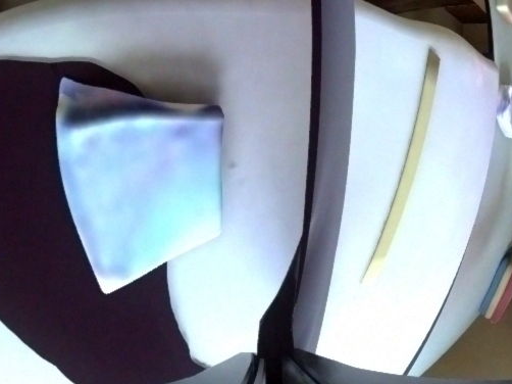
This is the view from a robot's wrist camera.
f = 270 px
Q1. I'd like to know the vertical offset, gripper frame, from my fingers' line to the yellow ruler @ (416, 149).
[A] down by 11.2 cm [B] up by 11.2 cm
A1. [B]

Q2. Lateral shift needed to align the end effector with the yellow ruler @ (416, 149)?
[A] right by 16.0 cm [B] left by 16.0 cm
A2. [A]

